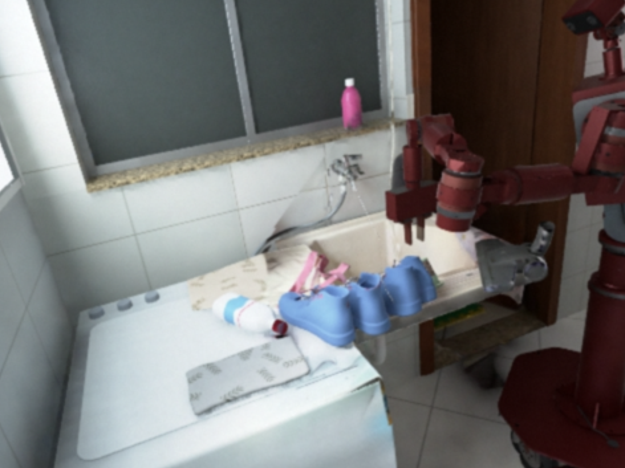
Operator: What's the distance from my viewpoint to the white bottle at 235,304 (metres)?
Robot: 1.11
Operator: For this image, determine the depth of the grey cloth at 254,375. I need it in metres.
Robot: 0.92
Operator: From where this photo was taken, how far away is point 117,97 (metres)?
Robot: 1.34
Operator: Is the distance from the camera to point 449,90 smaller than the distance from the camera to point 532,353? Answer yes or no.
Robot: No.
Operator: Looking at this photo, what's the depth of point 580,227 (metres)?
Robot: 2.20
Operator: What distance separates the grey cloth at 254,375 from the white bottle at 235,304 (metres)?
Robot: 0.23
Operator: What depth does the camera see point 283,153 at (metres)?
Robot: 1.48
